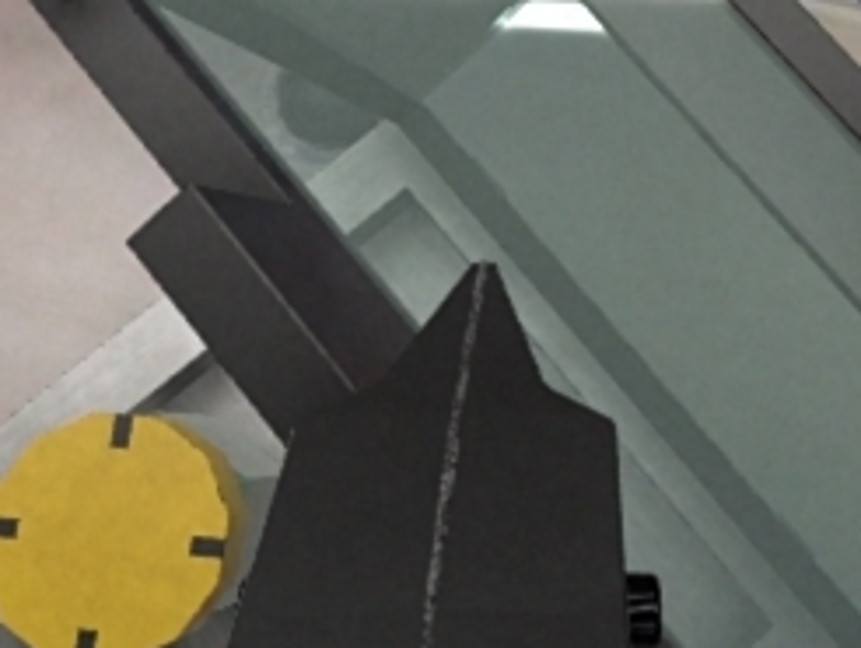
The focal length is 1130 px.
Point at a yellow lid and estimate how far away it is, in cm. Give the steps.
Position in the image: (92, 544)
Edge pixels: (63, 425), (160, 645)
Size in pixels = sqrt((160 - 63)**2 + (645 - 425)**2) = 240 px
Actual size ~ 6.1 cm
Depth = focal length * actual size / size in pixels = 1130 * 6.1 / 240 = 28.7 cm
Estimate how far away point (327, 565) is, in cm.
7.3
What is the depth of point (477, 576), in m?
0.07
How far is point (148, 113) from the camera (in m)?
0.14
